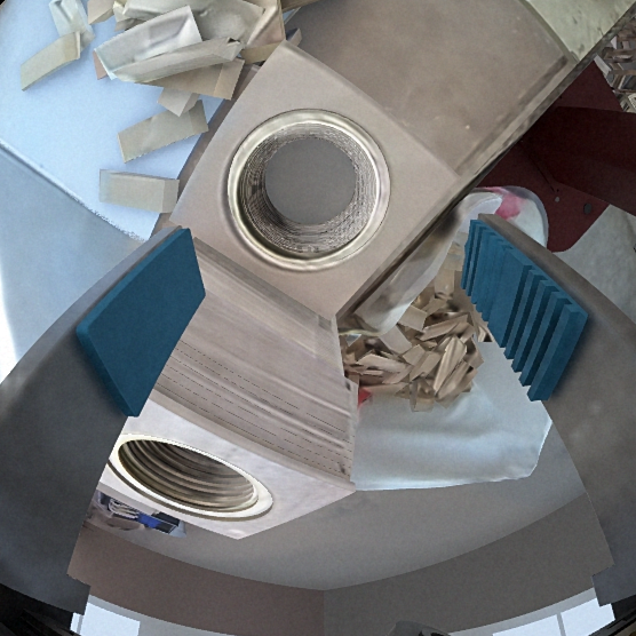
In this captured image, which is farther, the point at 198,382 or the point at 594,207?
the point at 594,207

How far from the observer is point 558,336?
0.04 meters

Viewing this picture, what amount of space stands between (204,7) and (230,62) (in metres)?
0.05

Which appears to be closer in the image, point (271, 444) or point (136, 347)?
point (136, 347)

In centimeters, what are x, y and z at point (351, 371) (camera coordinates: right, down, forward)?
(5.7, 9.1, 53.5)

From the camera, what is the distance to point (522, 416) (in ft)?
1.20

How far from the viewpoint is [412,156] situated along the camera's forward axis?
15.2cm

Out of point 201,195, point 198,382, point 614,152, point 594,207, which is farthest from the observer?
point 594,207

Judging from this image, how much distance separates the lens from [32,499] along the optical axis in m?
0.03

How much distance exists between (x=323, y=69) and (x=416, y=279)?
224 mm

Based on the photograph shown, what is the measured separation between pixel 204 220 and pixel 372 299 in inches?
9.55

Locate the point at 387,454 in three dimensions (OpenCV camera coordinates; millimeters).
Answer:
(117, 237, 507)

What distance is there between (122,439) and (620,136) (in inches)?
26.05

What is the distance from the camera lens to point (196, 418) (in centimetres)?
10.6

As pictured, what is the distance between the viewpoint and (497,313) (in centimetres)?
6.3

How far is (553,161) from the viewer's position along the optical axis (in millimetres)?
469

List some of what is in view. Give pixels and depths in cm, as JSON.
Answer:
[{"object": "square plate", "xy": [287, 498], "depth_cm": 13.5}]

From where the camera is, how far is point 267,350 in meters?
0.16
